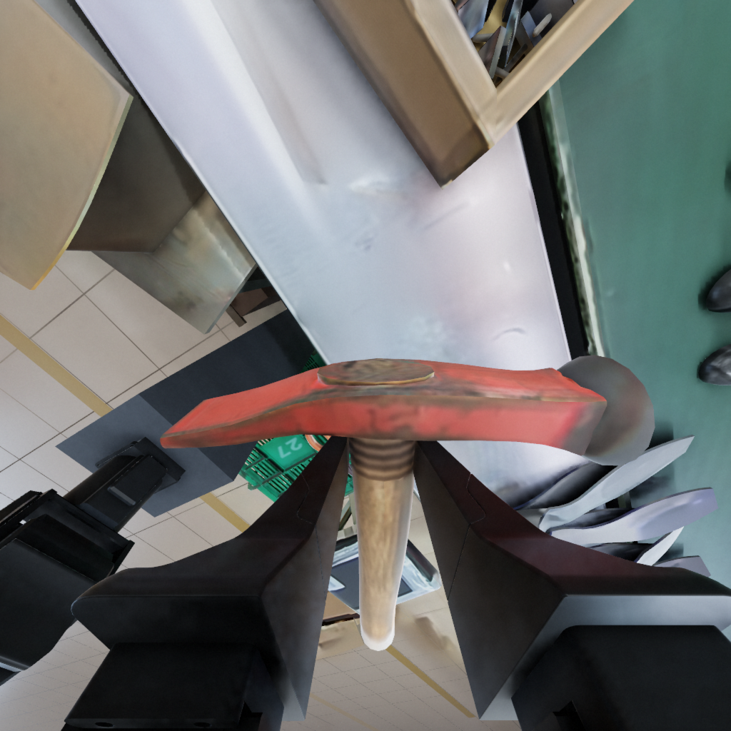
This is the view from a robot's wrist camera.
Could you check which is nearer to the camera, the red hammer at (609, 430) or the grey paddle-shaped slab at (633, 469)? the red hammer
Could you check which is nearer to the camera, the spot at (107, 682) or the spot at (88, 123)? the spot at (107, 682)
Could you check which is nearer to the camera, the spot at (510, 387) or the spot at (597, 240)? the spot at (510, 387)
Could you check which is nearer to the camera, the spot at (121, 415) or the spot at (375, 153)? the spot at (375, 153)
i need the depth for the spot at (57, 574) 158 mm
